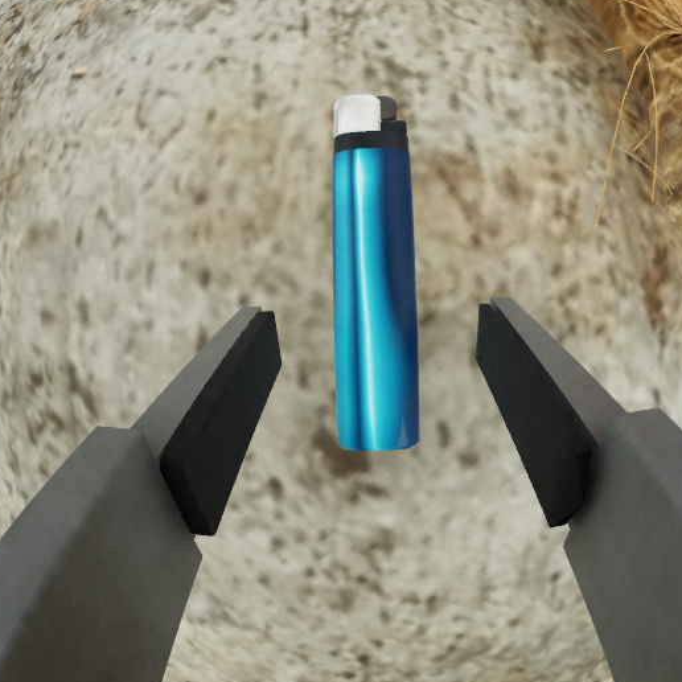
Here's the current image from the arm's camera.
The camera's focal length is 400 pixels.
1. Does the end effector need a leftward or rightward shift to align with the surface at x=621, y=42? Answer in JSON.
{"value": "right"}
2. Determine if the end effector, advanced 0.019 m along its pointing direction, would still be short of the surface at x=621, y=42. Answer in JSON.
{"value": true}
3. How far above or below the gripper's pointing line is the surface at x=621, y=42 in the wrist camera image? (Unit: m) Answer in JSON. Use signs: + is up.
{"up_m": 0.076}
